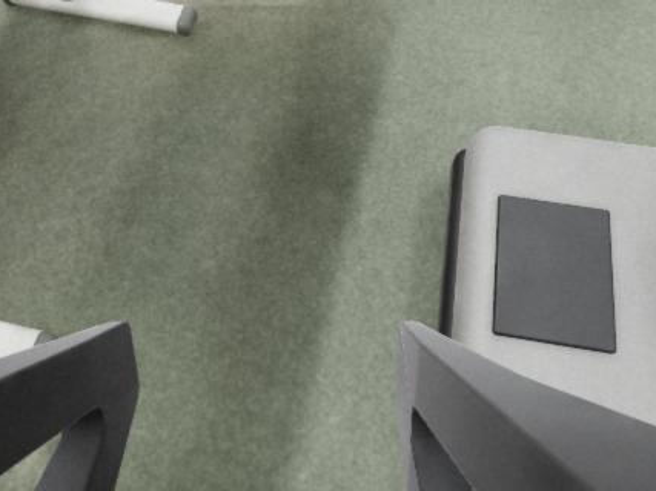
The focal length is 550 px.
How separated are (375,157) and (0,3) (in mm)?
872

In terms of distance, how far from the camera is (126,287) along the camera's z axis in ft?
2.947

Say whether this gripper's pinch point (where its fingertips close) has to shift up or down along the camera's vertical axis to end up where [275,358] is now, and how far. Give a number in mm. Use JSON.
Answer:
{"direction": "down", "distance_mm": 160}

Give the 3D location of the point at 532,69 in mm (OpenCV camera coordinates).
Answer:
(411, -354, 1106)

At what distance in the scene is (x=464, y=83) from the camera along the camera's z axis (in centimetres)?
108.8

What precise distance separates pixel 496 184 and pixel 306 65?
0.514 m

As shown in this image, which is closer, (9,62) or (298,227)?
(298,227)

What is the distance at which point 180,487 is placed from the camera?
0.779 meters

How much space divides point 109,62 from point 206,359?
64.9 cm

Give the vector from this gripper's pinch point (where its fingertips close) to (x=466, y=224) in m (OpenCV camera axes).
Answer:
(0.204, -0.047, 0.680)

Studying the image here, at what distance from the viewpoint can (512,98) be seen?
1075 mm

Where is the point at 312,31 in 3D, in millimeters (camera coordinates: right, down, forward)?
(-32, -446, 1135)

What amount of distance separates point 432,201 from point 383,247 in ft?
0.423

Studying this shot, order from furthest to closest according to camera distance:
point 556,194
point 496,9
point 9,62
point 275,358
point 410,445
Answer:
point 496,9
point 9,62
point 275,358
point 556,194
point 410,445

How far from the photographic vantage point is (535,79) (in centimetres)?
109.6

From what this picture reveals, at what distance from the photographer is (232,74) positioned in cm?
108.5

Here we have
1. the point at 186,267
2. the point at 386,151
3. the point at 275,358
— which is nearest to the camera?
the point at 275,358

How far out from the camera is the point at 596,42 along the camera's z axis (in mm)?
1139

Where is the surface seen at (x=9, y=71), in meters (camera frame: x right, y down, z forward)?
(-0.635, -0.348, 1.076)

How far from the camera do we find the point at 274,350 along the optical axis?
86.2cm

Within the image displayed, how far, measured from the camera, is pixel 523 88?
1086 mm

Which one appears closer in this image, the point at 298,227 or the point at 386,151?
the point at 298,227

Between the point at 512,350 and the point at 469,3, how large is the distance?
823 millimetres

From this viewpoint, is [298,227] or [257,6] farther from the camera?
[257,6]

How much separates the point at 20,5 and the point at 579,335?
124.0cm

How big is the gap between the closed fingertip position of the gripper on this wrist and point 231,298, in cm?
82.1

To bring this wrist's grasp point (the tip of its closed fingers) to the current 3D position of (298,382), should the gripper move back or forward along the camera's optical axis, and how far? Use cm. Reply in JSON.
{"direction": "forward", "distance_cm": 75.2}
